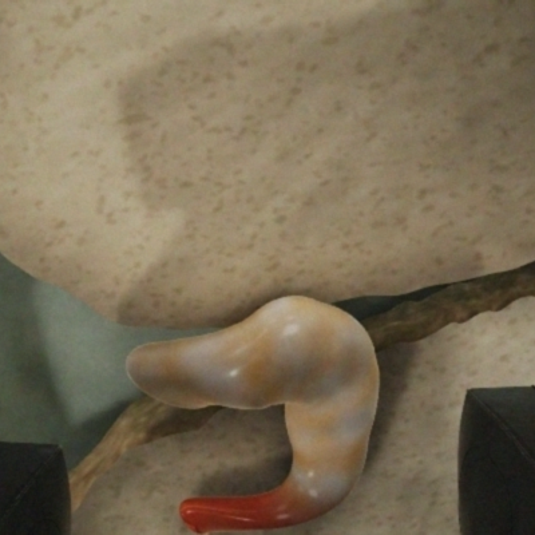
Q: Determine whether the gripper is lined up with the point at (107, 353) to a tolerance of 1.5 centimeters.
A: no
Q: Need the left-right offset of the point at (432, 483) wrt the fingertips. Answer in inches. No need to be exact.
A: 1 right
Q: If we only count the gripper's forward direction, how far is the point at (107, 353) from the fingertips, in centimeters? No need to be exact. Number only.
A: 6
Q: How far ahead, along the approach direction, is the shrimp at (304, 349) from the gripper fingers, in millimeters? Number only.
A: 11
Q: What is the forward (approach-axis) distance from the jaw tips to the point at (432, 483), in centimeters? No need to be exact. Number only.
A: 3
